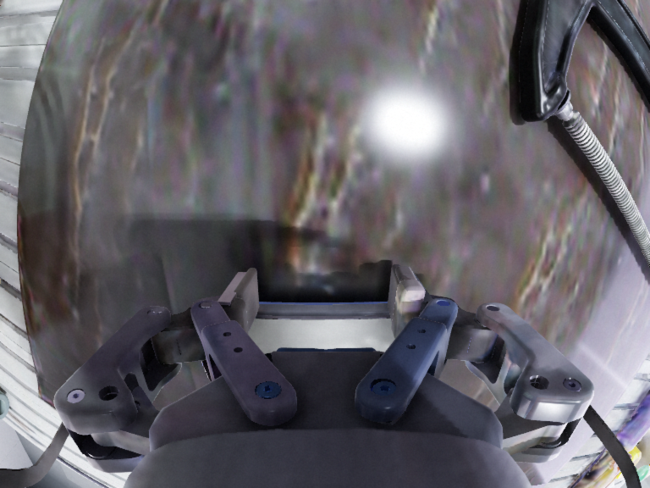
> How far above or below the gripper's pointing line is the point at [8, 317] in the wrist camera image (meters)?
Down: 0.052 m.
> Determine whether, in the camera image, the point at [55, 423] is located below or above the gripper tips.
Below.
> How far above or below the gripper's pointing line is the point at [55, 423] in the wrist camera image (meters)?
Down: 0.190 m.
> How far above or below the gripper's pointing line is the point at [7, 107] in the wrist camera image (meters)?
Up: 0.129 m.
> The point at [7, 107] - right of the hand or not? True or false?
False.
